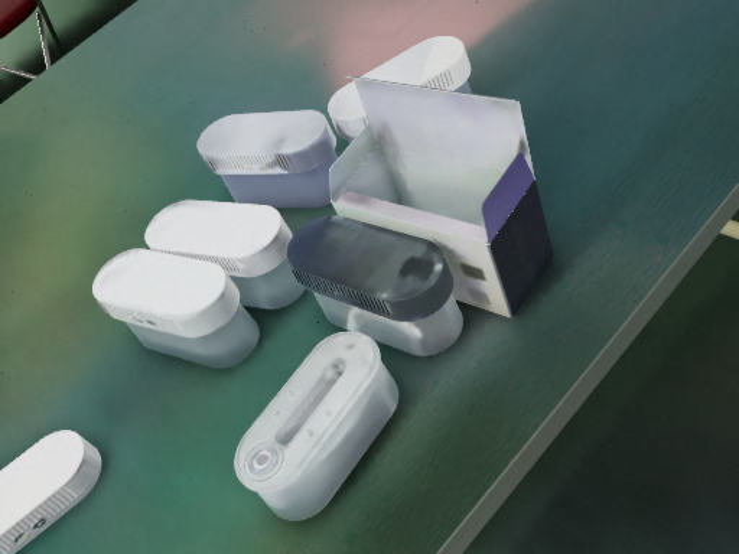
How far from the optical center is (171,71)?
1239mm

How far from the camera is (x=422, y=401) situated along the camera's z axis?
688mm

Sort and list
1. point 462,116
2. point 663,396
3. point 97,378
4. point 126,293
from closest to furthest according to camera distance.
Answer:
point 462,116, point 126,293, point 97,378, point 663,396

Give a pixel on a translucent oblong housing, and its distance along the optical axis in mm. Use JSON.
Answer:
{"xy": [324, 453], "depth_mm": 632}

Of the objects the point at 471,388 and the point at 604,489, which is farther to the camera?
the point at 604,489

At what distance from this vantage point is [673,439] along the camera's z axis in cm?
137.6

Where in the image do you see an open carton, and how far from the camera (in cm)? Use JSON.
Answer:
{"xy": [446, 162], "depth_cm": 73.1}

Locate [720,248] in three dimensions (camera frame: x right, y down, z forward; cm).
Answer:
(70.9, -5.7, 159.8)

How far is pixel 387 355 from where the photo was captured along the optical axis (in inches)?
28.86

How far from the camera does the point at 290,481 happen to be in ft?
1.994

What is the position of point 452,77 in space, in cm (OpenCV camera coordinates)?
(8.9, -21.6, 85.5)

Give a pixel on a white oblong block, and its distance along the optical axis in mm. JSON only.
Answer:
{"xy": [48, 494], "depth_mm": 720}

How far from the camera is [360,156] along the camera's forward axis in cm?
75.6

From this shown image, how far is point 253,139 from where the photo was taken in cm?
88.0

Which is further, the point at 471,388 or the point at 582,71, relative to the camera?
the point at 582,71

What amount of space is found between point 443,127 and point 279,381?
0.283m

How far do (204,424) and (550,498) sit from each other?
82.4cm

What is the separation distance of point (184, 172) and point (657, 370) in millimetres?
942

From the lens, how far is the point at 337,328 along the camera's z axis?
0.776m

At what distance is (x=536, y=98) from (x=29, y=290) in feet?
2.152
